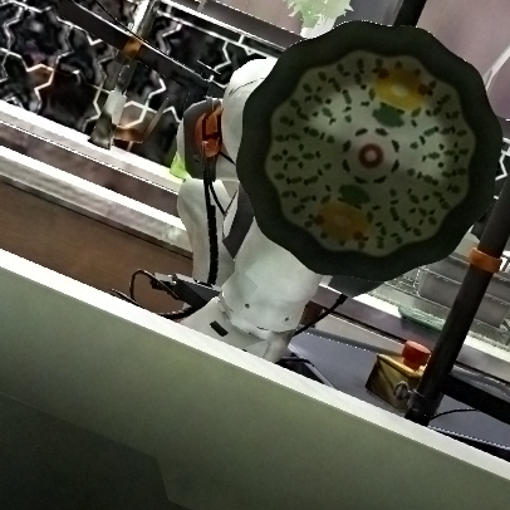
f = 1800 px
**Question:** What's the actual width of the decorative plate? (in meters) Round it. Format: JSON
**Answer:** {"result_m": 0.2}

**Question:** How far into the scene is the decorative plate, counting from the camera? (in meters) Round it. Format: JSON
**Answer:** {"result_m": 1.5}

